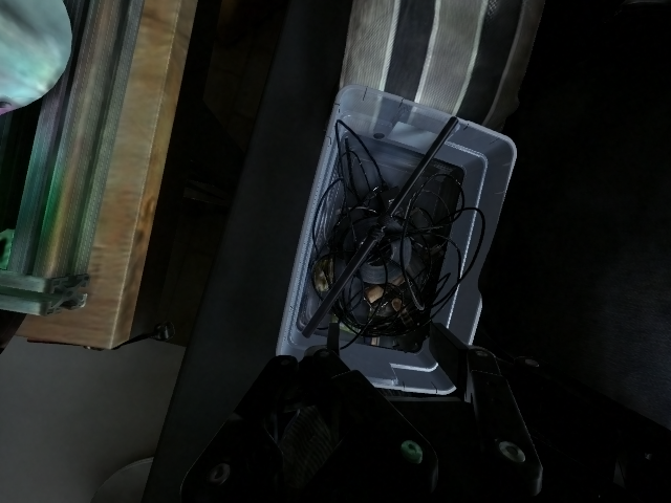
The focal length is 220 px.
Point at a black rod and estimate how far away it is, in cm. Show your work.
Location: (371, 240)
Opposite edges: (306, 338), (454, 116)
Size in the image = sqrt((454 - 306)**2 + (338 - 116)**2) = 267 px
True size ~ 55.6 cm
Depth = focal length * true size / size in the image = 220 * 55.6 / 267 = 45.8 cm
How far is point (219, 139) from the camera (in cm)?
41.9
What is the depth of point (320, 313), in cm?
49.3
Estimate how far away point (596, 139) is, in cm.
37.3
